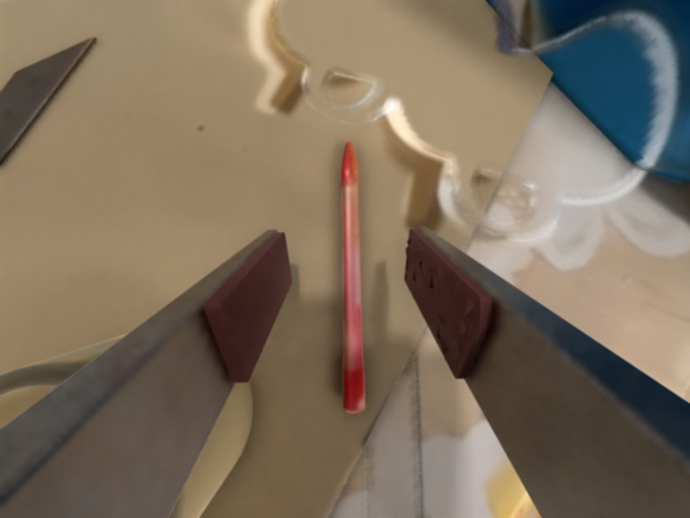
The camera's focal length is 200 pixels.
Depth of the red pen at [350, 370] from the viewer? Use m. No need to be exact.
0.10

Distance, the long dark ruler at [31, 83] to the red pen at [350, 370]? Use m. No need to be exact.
0.27

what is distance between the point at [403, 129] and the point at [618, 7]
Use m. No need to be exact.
0.12

